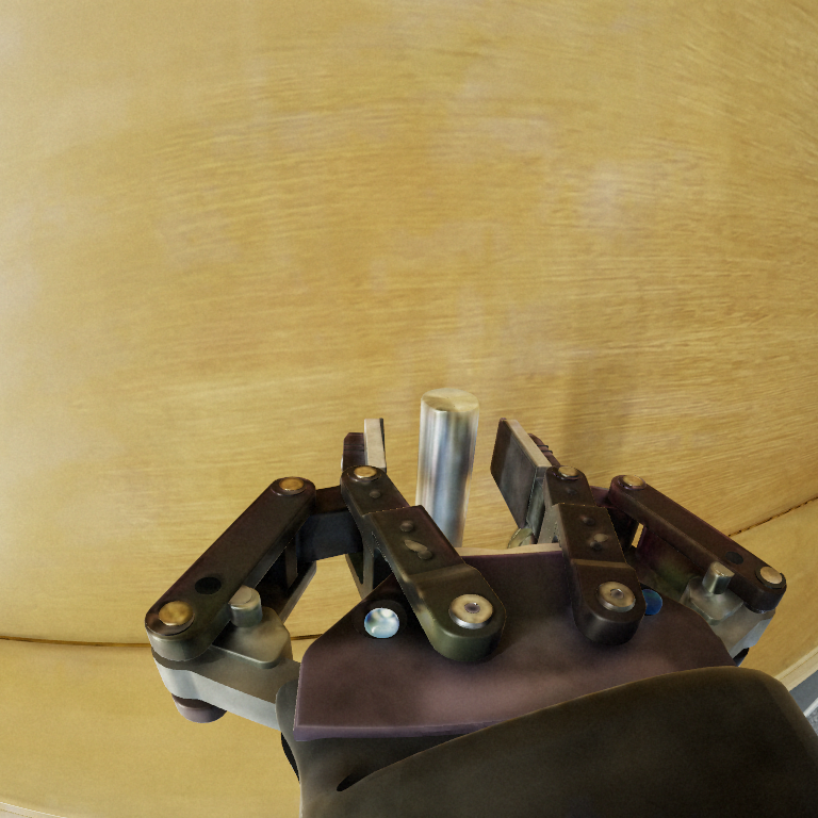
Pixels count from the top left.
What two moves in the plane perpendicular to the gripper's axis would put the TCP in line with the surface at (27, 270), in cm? Move 15.9 centimeters left and 6.8 centimeters up.
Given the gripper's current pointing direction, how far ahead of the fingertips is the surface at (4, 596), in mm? Approximately 14 millimeters.
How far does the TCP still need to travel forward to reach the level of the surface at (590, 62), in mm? Approximately 31 millimeters.
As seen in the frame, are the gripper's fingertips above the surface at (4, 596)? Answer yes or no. Yes.
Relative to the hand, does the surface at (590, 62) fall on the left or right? Right, judging by the image.
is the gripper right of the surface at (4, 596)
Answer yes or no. Yes.
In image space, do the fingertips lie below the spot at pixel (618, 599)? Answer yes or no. No.
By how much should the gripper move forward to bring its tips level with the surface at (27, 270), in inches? 0.4 inches more.
